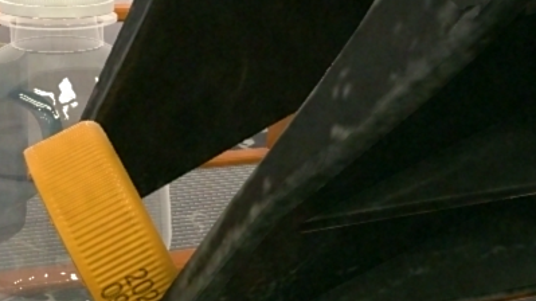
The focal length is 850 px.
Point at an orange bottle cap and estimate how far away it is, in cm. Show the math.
Position in the image: (112, 237)
Edge pixels: (69, 255), (147, 213)
Apparent span = sqrt((147 - 69)**2 + (255 - 213)**2) = 89 px
Real span ~ 1.3 cm
Distance = focal length * real span / apparent span = 850 * 1.3 / 89 = 12.4 cm
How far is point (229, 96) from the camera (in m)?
0.163
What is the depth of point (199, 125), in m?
0.164
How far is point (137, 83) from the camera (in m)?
0.152
